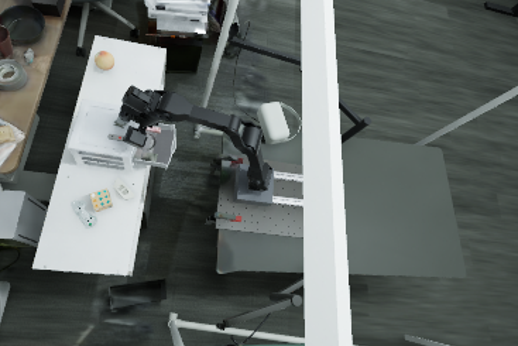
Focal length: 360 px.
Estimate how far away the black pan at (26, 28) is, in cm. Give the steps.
True size ≈ 18.9 cm
Edges: (9, 7), (38, 41)
Size in the image = √((38 − 9)² + (41 − 7)²) = 45 px
Distance = focal length × true size ÷ size in the image = 360 × 18.9 ÷ 45 = 151.2 cm
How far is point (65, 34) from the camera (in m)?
2.389
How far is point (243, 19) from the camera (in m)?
2.787
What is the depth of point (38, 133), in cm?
211.7
